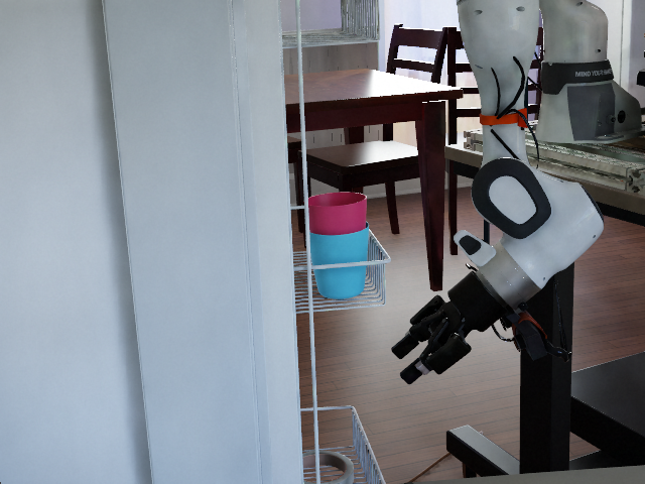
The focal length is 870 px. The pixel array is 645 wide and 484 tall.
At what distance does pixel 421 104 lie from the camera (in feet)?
10.172

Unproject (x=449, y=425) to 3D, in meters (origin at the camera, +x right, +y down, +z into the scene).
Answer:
(0.339, 0.487, 2.312)

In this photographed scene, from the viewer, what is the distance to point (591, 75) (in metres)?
1.529

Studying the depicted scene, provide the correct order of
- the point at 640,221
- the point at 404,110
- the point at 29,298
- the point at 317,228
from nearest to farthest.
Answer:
the point at 29,298
the point at 317,228
the point at 640,221
the point at 404,110

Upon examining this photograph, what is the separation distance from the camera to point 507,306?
122.4 centimetres

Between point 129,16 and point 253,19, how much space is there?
0.158 metres

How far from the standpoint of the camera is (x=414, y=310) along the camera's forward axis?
3131 mm

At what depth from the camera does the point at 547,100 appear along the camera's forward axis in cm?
157.7

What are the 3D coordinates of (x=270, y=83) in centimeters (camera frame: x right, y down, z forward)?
(-5.2, -15.8, 86.5)

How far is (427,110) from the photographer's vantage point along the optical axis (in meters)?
3.094

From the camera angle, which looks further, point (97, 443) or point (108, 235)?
point (97, 443)

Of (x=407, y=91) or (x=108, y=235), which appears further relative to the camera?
(x=407, y=91)

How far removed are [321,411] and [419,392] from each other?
29.6 centimetres

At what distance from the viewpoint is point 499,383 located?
253.2 centimetres

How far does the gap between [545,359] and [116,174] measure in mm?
1129

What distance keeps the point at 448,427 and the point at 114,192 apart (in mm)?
1696

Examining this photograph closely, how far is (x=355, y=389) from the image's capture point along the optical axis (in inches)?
99.99
